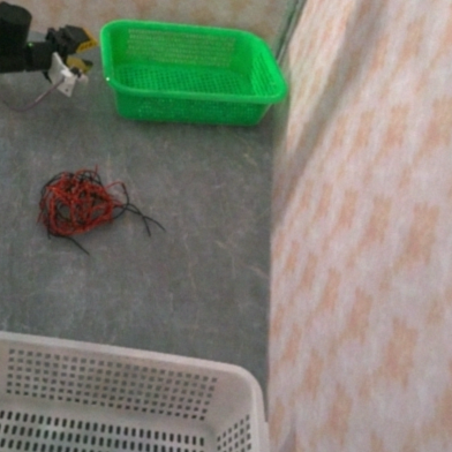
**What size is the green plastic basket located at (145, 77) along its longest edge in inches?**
14.9 in

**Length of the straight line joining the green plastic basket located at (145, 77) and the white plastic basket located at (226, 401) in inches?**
29.6 in

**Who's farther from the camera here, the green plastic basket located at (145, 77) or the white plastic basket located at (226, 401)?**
the green plastic basket

